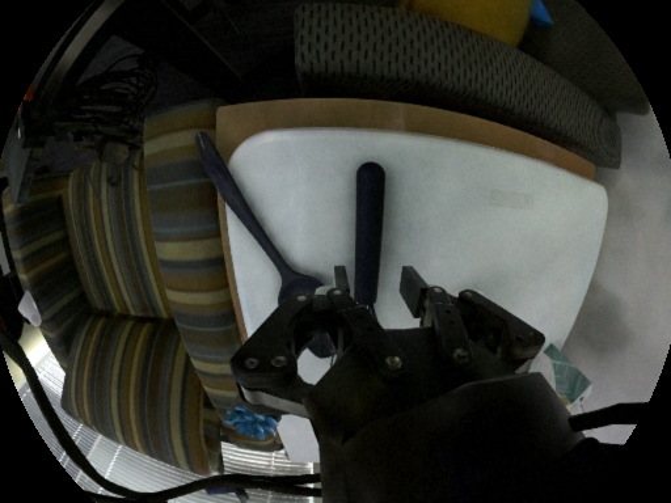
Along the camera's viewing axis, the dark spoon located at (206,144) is seven inches out.
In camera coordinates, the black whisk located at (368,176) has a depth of seven inches.
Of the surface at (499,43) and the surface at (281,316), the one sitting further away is the surface at (499,43).
